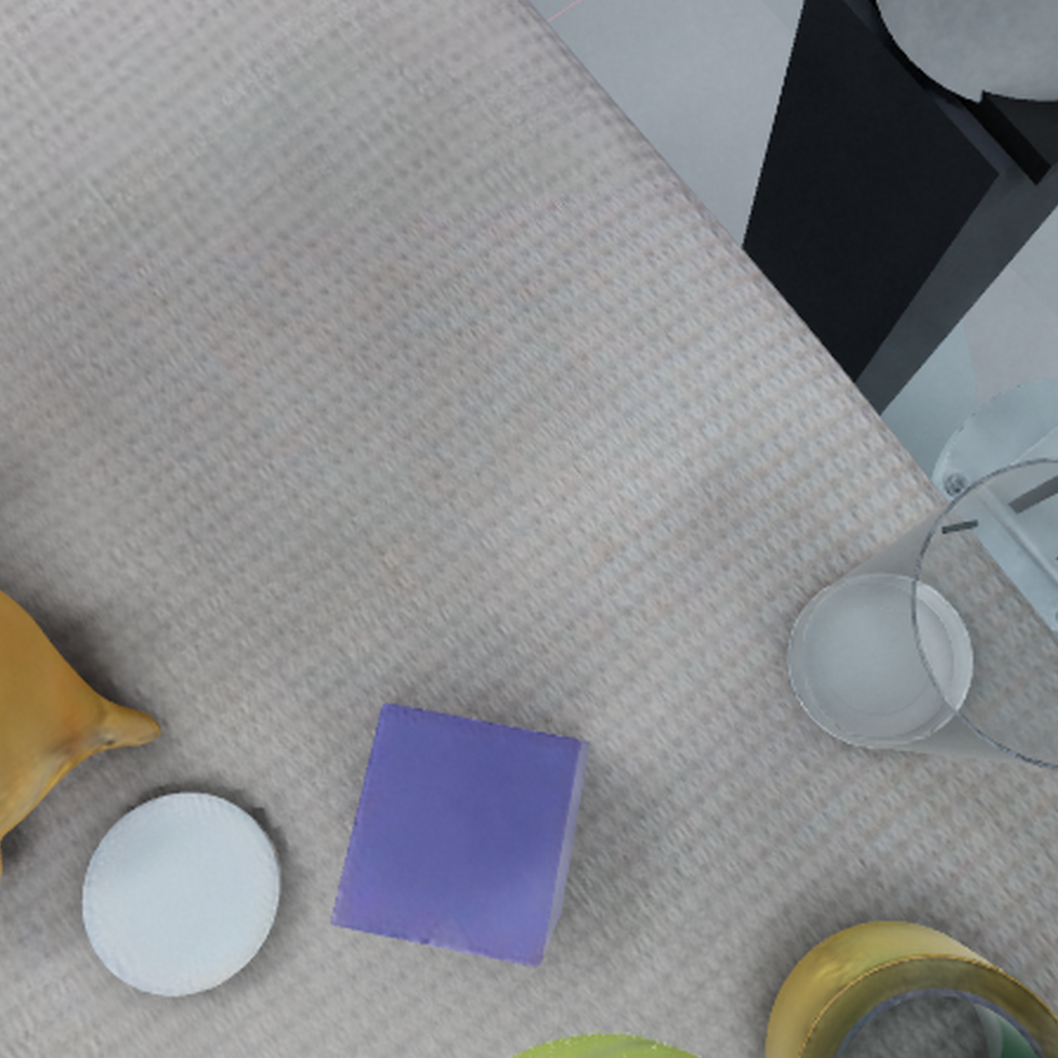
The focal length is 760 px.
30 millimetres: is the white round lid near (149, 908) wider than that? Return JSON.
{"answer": true}
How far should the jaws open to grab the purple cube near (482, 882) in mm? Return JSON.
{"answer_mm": 79}
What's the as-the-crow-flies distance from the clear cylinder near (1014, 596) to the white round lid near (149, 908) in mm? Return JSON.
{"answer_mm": 348}
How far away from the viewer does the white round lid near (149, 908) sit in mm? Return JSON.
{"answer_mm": 300}
